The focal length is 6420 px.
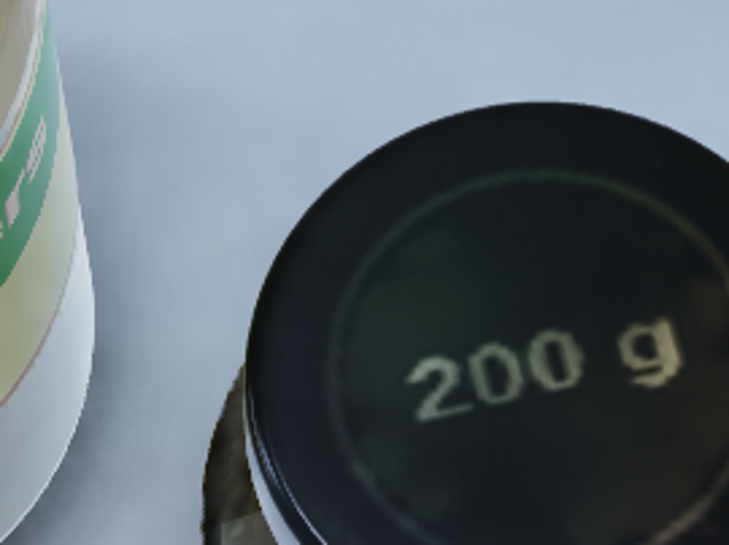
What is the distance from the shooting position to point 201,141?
730mm

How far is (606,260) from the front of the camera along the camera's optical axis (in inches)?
24.67

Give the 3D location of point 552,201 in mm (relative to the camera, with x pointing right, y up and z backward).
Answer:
(18, 7, -629)

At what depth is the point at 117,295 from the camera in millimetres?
723

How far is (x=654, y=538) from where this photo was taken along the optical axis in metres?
0.616

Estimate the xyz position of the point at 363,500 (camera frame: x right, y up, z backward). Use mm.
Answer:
(0, -22, -618)

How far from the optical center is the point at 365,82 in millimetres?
732

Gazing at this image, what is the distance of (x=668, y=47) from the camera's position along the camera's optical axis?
733 millimetres

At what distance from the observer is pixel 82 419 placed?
71.8 cm

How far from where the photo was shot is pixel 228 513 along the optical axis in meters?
0.657

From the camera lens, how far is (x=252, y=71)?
733 millimetres

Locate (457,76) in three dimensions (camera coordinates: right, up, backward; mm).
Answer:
(11, 22, -732)
